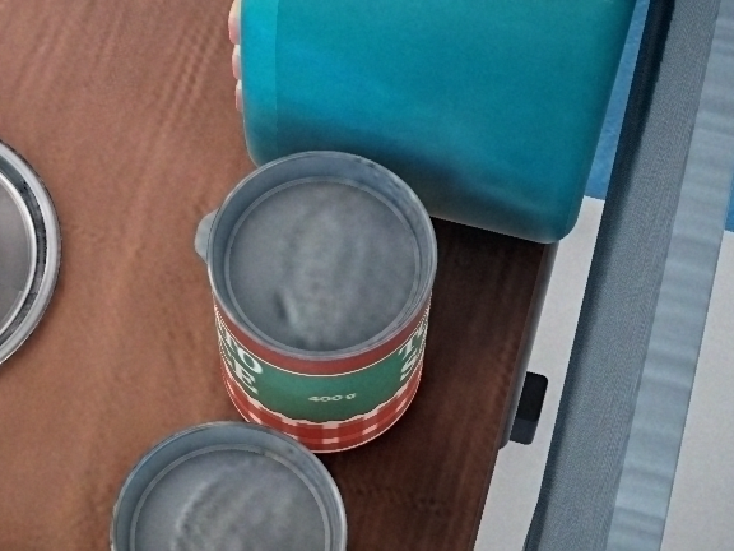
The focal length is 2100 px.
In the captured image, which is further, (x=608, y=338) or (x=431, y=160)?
(x=431, y=160)

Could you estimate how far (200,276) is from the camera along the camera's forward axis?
0.68 m

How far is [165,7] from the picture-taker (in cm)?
72.0

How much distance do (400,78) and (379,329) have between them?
0.07m

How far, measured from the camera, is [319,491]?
0.60 m

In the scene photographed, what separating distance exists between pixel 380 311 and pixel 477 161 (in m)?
0.05

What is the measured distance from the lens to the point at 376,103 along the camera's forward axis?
596 mm

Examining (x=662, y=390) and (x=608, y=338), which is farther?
(x=608, y=338)

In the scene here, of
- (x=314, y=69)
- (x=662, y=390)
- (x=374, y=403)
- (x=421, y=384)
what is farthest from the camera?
(x=421, y=384)

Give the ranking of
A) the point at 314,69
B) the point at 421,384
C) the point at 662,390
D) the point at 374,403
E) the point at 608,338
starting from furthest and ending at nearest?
the point at 421,384
the point at 374,403
the point at 314,69
the point at 608,338
the point at 662,390

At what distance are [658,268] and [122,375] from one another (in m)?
0.33

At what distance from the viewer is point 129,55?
0.71m

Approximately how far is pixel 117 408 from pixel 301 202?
0.10 metres

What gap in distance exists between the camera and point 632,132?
67.9 centimetres

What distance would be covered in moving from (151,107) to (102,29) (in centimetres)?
3.5

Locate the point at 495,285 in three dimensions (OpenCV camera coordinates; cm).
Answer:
(4.2, 0.3, 68.2)

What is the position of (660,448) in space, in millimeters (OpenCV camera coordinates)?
(47, 28, 338)

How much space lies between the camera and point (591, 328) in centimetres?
62.6

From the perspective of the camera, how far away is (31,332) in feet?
2.19

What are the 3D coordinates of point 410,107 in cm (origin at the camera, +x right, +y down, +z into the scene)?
(1.2, -4.7, 59.3)

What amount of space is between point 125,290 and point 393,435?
0.326ft

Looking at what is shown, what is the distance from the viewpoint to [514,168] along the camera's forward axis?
1.999ft

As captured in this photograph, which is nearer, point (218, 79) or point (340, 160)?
point (340, 160)
